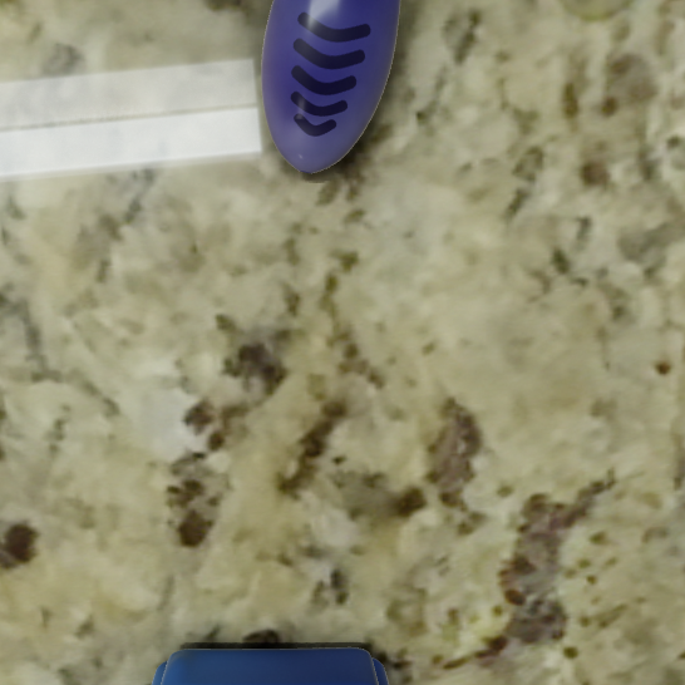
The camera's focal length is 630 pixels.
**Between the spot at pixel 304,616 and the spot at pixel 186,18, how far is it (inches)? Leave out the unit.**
4.0

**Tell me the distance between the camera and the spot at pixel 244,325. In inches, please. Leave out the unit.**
4.0

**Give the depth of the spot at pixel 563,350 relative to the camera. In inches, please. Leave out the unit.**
4.3

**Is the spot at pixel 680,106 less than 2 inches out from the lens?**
no

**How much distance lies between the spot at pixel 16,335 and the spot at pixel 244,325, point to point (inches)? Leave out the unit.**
1.5

